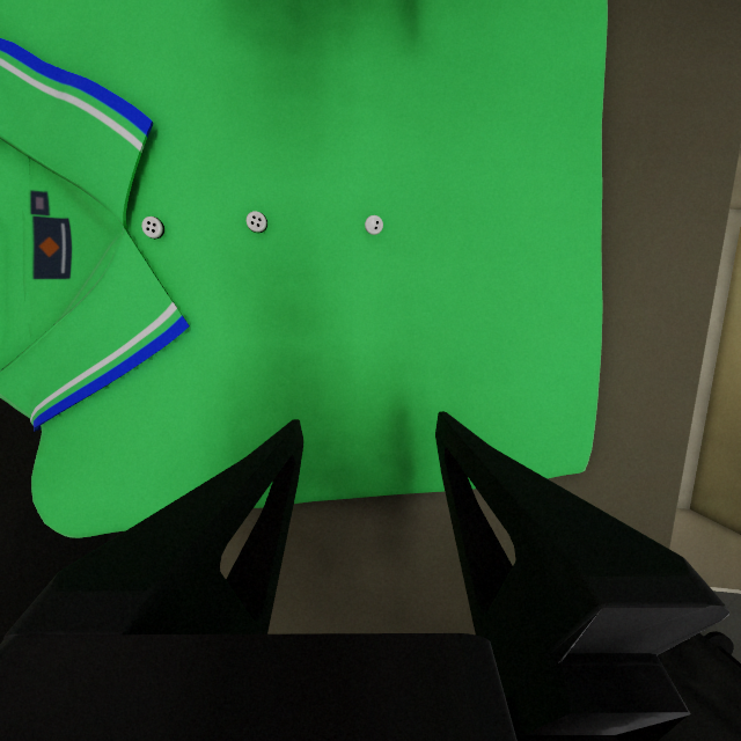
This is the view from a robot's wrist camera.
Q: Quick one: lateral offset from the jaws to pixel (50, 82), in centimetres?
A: 16.5 centimetres left.
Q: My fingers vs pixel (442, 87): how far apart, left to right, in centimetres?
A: 4.0 centimetres right.
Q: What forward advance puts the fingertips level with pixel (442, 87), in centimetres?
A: 12.0 centimetres.
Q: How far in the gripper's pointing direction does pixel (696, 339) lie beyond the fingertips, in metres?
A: 0.064 metres.
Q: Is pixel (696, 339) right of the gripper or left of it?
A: Right.
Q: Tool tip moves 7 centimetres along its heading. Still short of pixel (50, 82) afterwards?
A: Yes.
